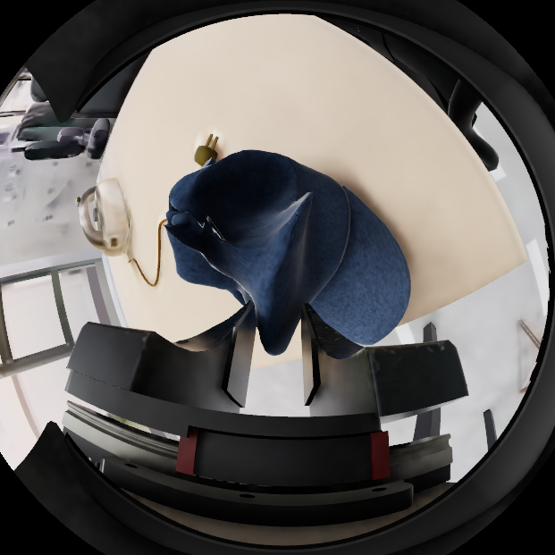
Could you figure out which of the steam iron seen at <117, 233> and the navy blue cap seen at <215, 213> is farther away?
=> steam iron
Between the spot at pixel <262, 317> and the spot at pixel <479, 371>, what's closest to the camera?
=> spot at pixel <262, 317>
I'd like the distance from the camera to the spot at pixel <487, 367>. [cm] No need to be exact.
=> 63
